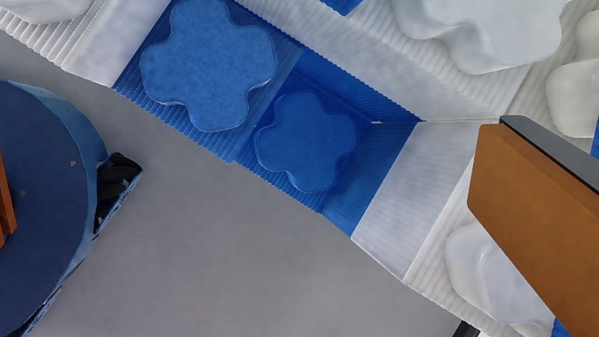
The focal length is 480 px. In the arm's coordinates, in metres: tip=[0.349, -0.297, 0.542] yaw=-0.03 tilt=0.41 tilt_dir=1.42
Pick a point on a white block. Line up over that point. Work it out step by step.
White block: at (450, 17)
Spot straight below the gripper: (221, 133)
Error right in the picture ≈ 0.160 m
Error up in the picture ≈ 0.080 m
Picture right, in the arm's axes = (cos(yaw), sin(yaw)) = (cos(-0.03), sin(-0.03)) = (1.000, -0.030)
Picture up, in the arm's axes = (-sin(yaw), cos(yaw)) = (0.030, 1.000)
Move = error right × picture right + error up × picture up = 0.160 × (1.000, -0.030) + 0.080 × (0.030, 1.000) = (0.162, 0.075) m
New position = tip + move = (0.349, -0.297) + (0.162, 0.075) = (0.511, -0.222) m
Length of the move = √(0.162² + 0.075²) = 0.179 m
Lined up already (within 0.02 m)? 0.179 ≥ 0.02, so no
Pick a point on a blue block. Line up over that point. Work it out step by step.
Blue block: at (198, 39)
Spot straight below the gripper: (221, 133)
Error right in the picture ≈ -0.021 m
Error up in the picture ≈ 0.093 m
Picture right, in the arm's axes = (cos(yaw), sin(yaw)) = (cos(-0.03), sin(-0.03)) = (1.000, -0.030)
Picture up, in the arm's axes = (-sin(yaw), cos(yaw)) = (0.030, 1.000)
Move = error right × picture right + error up × picture up = -0.021 × (1.000, -0.030) + 0.093 × (0.030, 1.000) = (-0.018, 0.094) m
New position = tip + move = (0.349, -0.297) + (-0.018, 0.094) = (0.331, -0.203) m
Length of the move = √((-0.018)² + 0.094²) = 0.096 m
Lined up already (within 0.02 m)? 0.096 ≥ 0.02, so no
